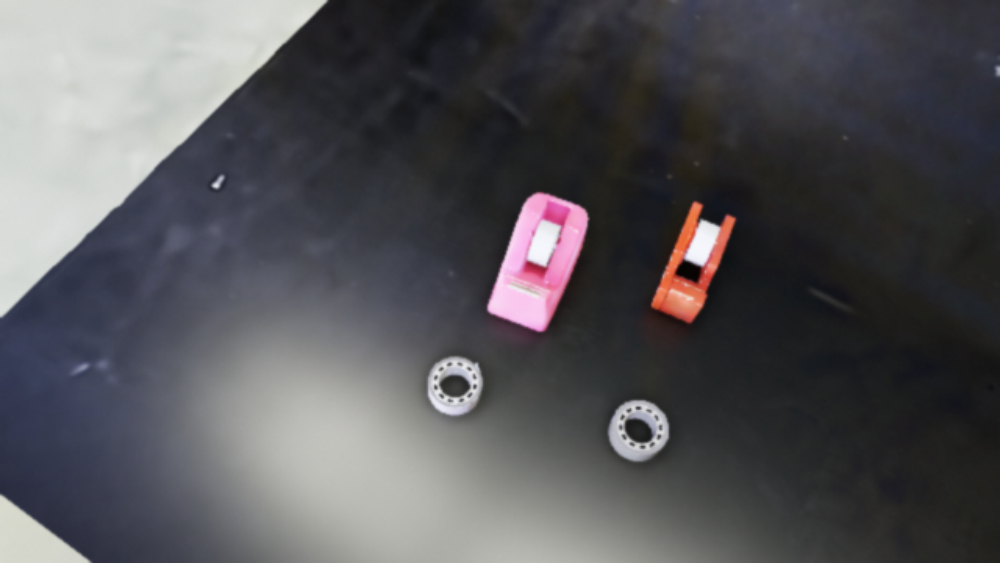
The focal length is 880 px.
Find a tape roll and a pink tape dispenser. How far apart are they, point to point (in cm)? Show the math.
Tape roll: at (632, 407), depth ≈ 65.9 cm
Pink tape dispenser: at (538, 285), depth ≈ 68.7 cm
Offset in the image plane ≈ 11.5 cm
Depth offset = 68.7 - 65.9 = 2.8 cm
Distance = √(offset in the image plane² + depth offset²) = √(11.5² + 2.8²) = 11.8 cm
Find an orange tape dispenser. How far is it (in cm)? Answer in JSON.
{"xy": [691, 302], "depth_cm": 68.3}
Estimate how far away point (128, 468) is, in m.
0.63
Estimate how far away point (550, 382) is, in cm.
68.2
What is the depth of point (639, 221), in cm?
75.6
